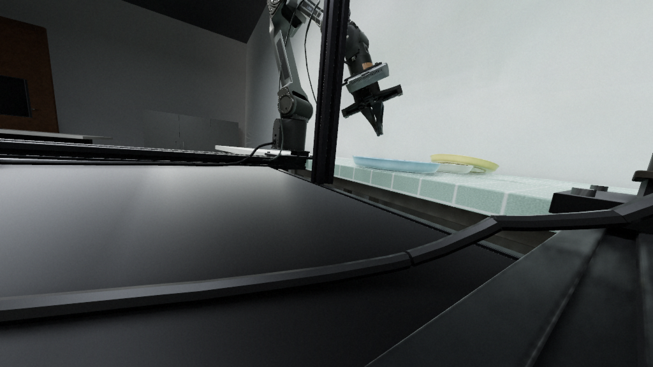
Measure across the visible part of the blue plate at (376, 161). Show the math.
True size ≈ 16.1 cm
Edges: (353, 161), (437, 169)
Size in the image = √((437 - 353)² + (169 - 161)²) = 84 px
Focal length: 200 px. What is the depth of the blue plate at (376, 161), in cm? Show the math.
Distance from the camera = focal length · true size / size in the image = 200 · 16.1 / 84 = 38.3 cm
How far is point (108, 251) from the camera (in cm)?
8.3
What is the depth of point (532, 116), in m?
0.62
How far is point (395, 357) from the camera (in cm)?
2.5
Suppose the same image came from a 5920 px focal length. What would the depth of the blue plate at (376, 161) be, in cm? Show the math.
Distance from the camera = focal length · true size / size in the image = 5920 · 16.1 / 84 = 1134.7 cm
